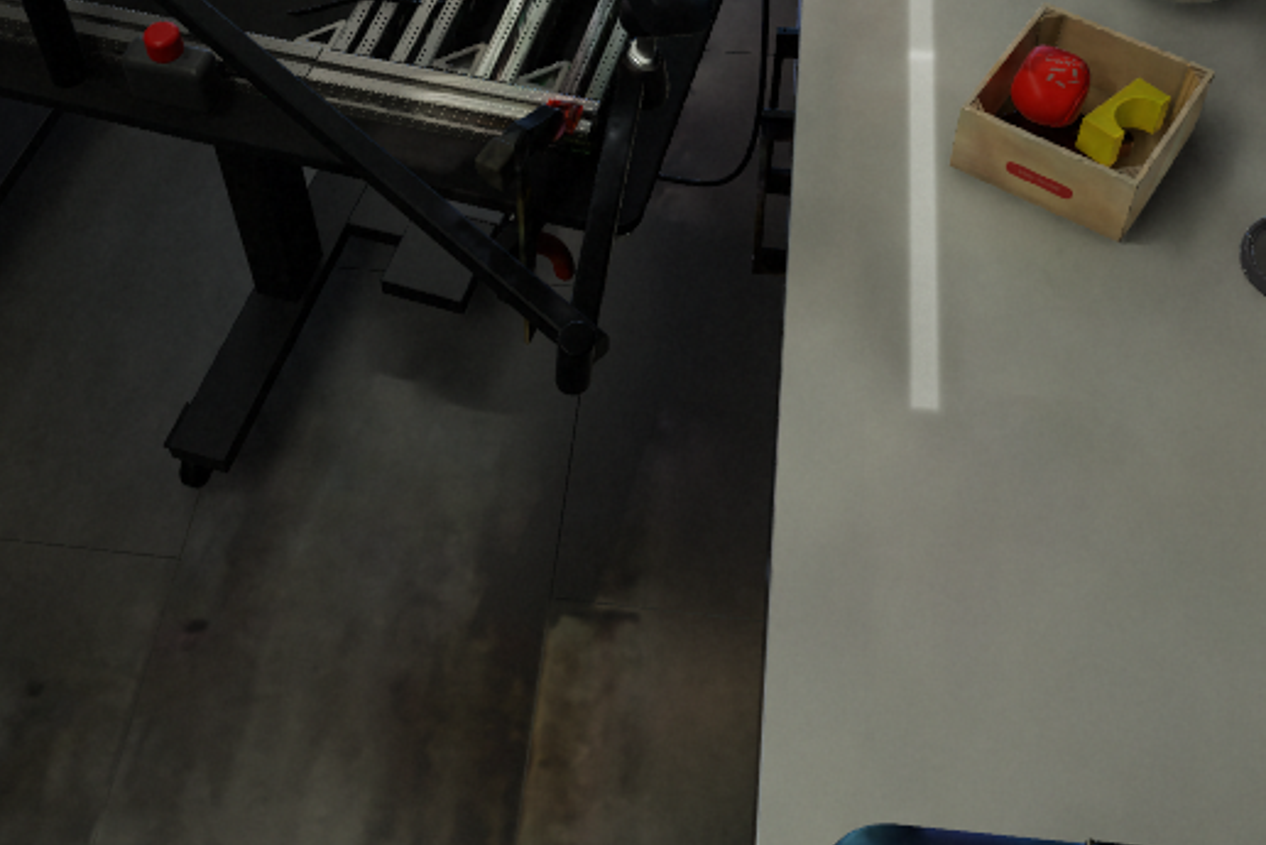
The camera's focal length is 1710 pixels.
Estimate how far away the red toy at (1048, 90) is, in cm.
124.4
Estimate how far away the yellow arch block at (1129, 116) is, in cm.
122.6
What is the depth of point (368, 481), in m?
2.125
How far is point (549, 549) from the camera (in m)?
2.044
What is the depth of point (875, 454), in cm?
111.8
